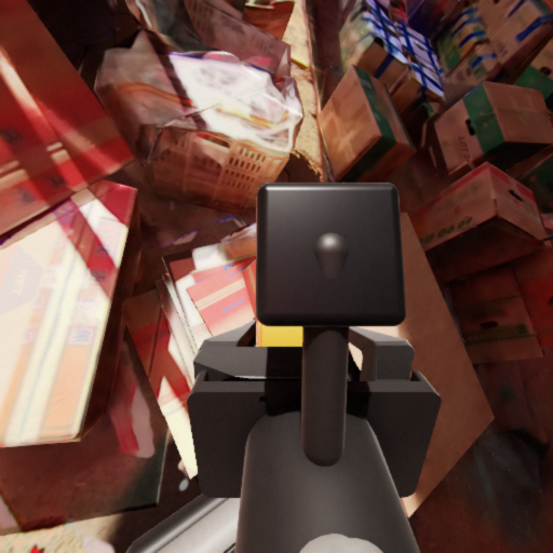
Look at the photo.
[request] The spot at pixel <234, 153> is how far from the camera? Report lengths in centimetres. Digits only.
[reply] 65.7
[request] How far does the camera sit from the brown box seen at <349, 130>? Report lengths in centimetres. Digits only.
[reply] 114.3
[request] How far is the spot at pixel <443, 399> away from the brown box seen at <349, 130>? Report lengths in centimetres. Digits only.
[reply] 113.7
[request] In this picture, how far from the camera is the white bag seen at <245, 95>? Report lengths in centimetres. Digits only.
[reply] 62.7
